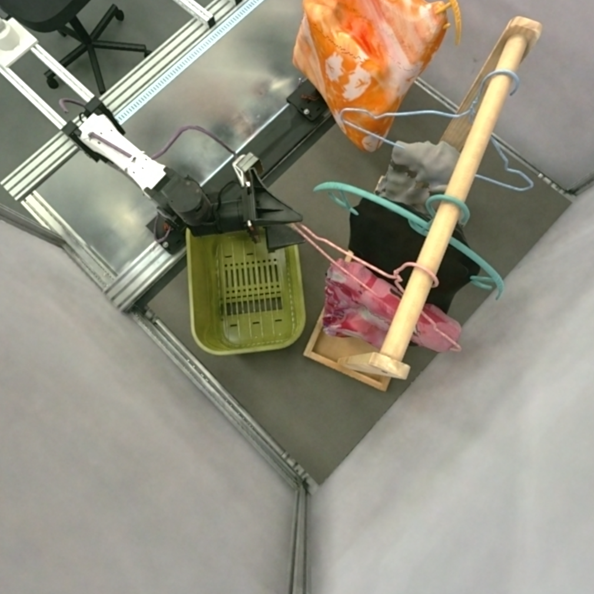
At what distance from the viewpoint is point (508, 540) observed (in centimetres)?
32.2

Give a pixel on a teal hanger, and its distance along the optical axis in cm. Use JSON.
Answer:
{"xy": [465, 210], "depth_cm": 46.0}

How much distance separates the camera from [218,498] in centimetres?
61.7

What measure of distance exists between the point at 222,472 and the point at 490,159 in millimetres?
1147

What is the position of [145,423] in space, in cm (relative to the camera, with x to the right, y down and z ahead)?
(-27.2, 22.7, 63.0)

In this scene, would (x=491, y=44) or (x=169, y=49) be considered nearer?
(x=491, y=44)

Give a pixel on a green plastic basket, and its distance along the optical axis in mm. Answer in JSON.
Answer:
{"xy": [211, 284], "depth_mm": 1005}

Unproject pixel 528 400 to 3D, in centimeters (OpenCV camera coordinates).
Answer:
(30.6, 13.6, 46.5)

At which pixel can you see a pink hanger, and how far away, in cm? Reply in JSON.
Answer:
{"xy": [400, 279], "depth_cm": 52.6}

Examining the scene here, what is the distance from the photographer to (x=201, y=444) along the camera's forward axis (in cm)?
74.4

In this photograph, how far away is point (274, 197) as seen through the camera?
0.595 metres

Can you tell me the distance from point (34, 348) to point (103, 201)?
71.4 centimetres

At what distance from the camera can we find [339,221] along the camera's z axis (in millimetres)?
1072

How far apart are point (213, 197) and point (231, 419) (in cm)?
67.0

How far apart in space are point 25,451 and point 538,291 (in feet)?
2.922

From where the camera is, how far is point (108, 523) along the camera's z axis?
390 millimetres

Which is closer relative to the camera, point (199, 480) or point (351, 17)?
point (199, 480)

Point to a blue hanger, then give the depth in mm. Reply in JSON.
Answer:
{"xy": [418, 112], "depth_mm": 608}

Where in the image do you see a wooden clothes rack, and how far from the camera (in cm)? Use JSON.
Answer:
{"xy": [394, 347], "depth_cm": 42.9}

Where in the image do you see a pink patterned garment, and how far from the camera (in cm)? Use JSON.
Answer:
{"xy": [337, 301], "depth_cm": 77.3}

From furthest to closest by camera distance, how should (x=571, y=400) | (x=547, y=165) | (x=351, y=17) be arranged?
(x=547, y=165), (x=351, y=17), (x=571, y=400)

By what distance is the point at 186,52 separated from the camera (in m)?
1.207

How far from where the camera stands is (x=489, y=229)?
1.050 meters
